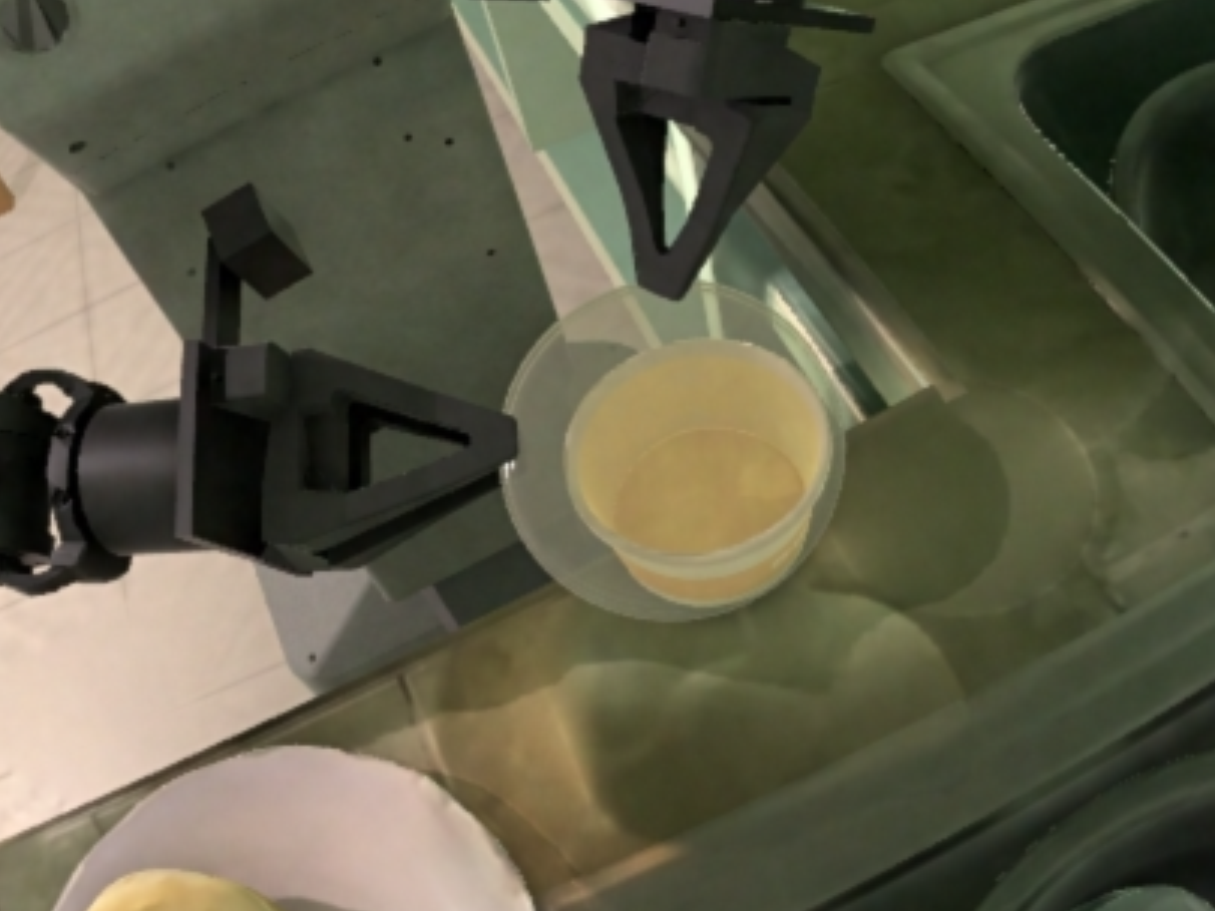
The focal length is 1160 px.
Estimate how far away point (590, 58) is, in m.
0.35
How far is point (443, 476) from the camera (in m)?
0.38
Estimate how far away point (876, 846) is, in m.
0.39
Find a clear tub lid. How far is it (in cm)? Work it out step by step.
Position in the image: (693, 440)
Endpoints: (520, 450), (844, 450)
Apparent size = 844 - 520 = 324 px
Physical size ≈ 10.7 cm
Depth = focal length × physical size / apparent size = 1160 × 10.7 / 324 = 38.3 cm
